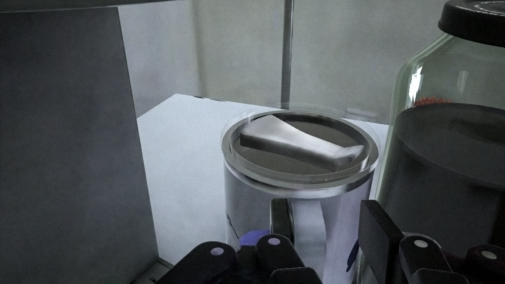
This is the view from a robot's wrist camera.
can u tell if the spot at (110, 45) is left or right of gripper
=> Left.
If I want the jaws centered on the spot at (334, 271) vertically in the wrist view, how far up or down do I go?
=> 4.9 cm down.
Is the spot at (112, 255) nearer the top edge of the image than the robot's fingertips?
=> No.
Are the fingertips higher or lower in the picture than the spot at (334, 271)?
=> Higher.
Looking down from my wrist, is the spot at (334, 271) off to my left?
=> No.
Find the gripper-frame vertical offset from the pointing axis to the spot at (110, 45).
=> 7.5 cm up.
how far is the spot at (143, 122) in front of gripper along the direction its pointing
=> About 30.0 cm.
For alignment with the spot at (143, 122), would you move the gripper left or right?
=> Left.
